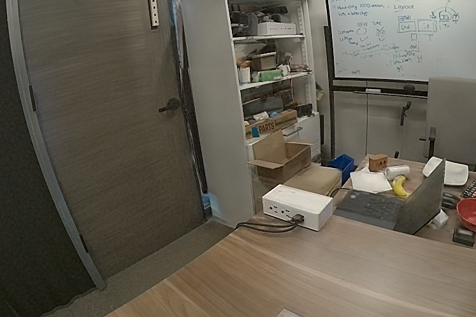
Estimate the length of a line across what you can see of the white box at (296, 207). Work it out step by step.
Physical span: about 15.4 cm
Opposite edges: (261, 198), (330, 216)
Span in the image = sqrt((330 - 261)^2 + (216 - 198)^2) = 71 px
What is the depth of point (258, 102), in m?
1.694
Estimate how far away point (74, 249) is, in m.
1.330
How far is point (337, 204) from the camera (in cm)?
86.8
